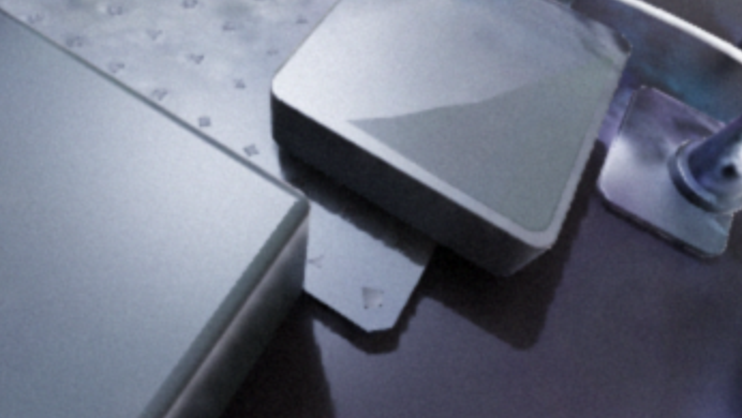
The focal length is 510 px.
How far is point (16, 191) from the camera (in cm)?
12.1
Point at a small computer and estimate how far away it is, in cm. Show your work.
Position in the image: (380, 93)
Edge pixels: (309, 30), (585, 168)
Size in pixels = √((585 − 309)² + (168 − 30)²) = 309 px
Real size ≈ 11.9 cm
Depth = focal length × real size ÷ size in pixels = 510 × 11.9 ÷ 309 = 19.6 cm
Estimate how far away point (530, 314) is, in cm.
21.1
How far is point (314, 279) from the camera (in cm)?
19.6
